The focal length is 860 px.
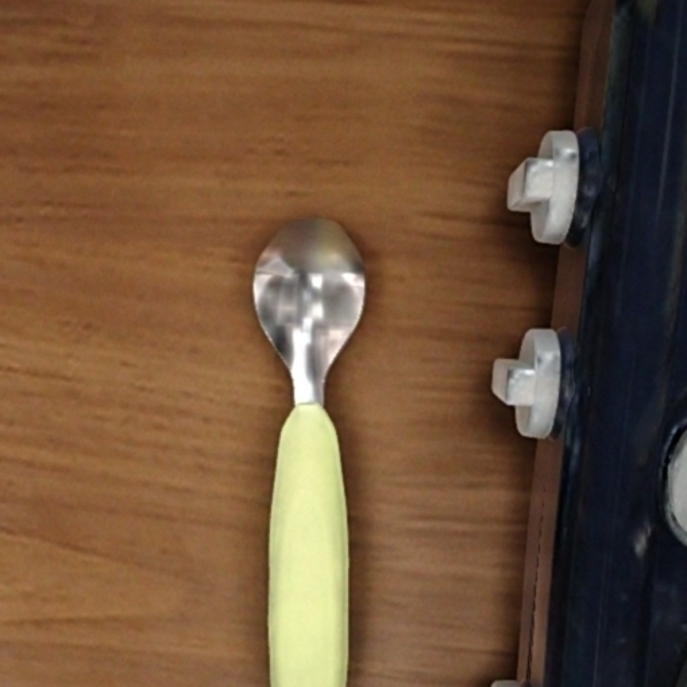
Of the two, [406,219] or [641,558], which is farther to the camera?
[406,219]

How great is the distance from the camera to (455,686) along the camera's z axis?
24.1 centimetres

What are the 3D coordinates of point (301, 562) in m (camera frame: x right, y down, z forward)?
(-0.011, 0.057, 0.226)

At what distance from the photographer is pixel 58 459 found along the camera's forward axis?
0.797 ft

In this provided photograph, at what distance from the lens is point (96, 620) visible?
24.4cm

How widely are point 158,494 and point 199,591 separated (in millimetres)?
30

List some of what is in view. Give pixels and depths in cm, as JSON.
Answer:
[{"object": "spoon", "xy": [309, 551], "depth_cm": 22.5}]

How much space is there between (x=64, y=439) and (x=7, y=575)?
43 mm

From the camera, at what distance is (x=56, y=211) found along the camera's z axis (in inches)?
9.47

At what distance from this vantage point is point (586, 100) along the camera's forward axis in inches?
8.55

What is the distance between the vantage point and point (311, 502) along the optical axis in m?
0.225

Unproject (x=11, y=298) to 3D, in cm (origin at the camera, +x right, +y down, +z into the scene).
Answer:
(-9.3, -1.2, 24.2)

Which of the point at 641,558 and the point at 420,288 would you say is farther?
the point at 420,288

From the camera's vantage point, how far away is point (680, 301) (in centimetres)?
19.4

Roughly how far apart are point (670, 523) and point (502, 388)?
0.048 m

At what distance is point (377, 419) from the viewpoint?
9.42 inches

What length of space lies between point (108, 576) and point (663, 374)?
0.159 m

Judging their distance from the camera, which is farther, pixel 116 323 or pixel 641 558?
pixel 116 323
